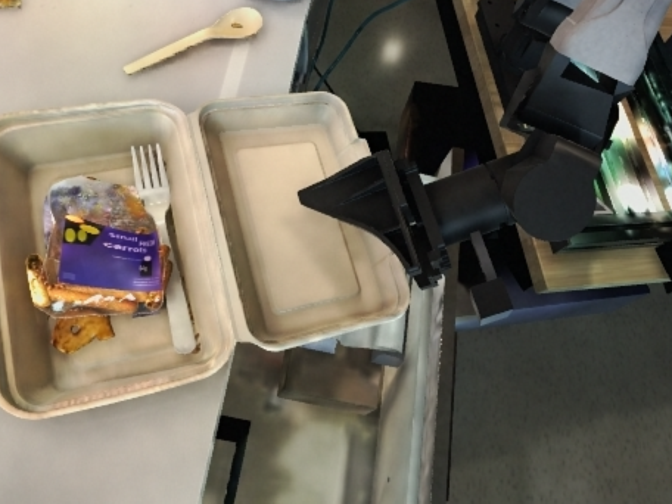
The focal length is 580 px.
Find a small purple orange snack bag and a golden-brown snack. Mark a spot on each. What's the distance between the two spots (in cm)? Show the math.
Small purple orange snack bag: pixel (128, 273), depth ≈ 43.2 cm
Golden-brown snack: pixel (86, 330), depth ≈ 44.2 cm
Gap in the image plane ≈ 5.8 cm
Depth gap = 44.2 - 43.2 = 1.0 cm
Distance = sqrt(gap in the image plane^2 + depth gap^2) = sqrt(5.8^2 + 1.0^2) = 5.9 cm
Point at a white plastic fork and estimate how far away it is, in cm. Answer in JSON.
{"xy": [161, 202], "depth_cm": 50.1}
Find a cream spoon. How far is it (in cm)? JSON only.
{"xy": [224, 28], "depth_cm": 59.1}
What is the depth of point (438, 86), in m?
1.419
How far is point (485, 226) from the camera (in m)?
0.477
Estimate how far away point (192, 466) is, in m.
0.428
